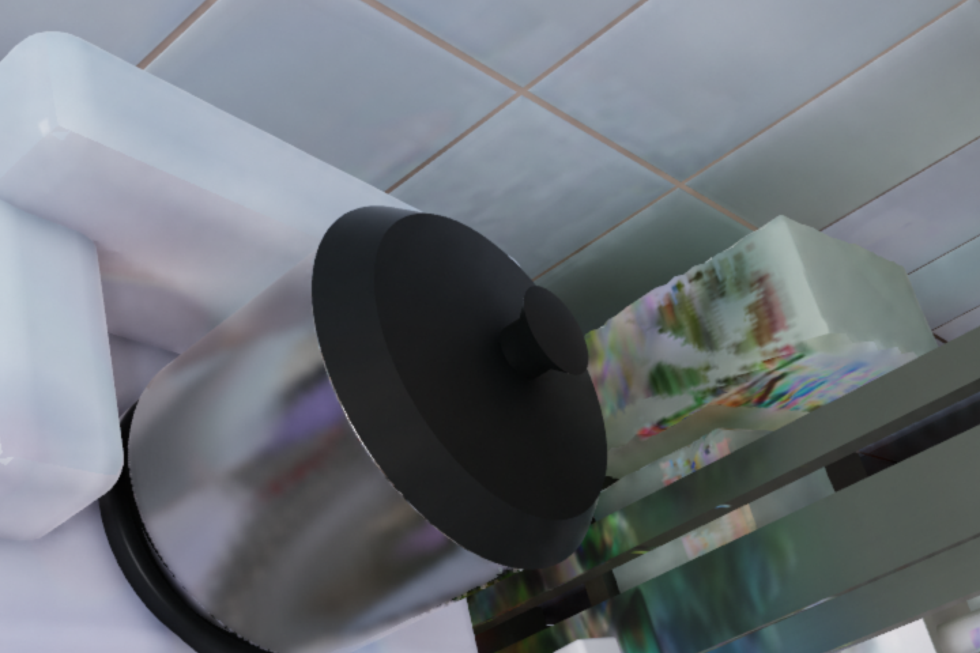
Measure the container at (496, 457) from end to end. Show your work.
Actual size ≈ 15.3 cm
Opposite edges: (322, 238), (594, 510)
Size in pixels = sqrt((594 - 322)^2 + (510 - 238)^2) = 385 px
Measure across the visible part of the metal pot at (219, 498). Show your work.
Actual size ≈ 14.5 cm
Opposite edges: (195, 342), (383, 636)
Size in pixels = sqrt((383 - 195)^2 + (636 - 342)^2) = 349 px
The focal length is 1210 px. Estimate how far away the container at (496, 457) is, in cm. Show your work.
Distance from the camera = focal length * actual size / size in pixels = 1210 * 15.3 / 385 = 48.1 cm
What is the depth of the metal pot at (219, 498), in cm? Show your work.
Distance from the camera = focal length * actual size / size in pixels = 1210 * 14.5 / 349 = 50.3 cm
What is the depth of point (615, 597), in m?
0.854
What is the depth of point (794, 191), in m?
1.006
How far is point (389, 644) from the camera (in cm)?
62.7
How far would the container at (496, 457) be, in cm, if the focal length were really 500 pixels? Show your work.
Distance from the camera = focal length * actual size / size in pixels = 500 * 15.3 / 385 = 19.9 cm
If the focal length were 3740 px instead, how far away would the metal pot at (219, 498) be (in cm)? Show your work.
Distance from the camera = focal length * actual size / size in pixels = 3740 * 14.5 / 349 = 155.4 cm
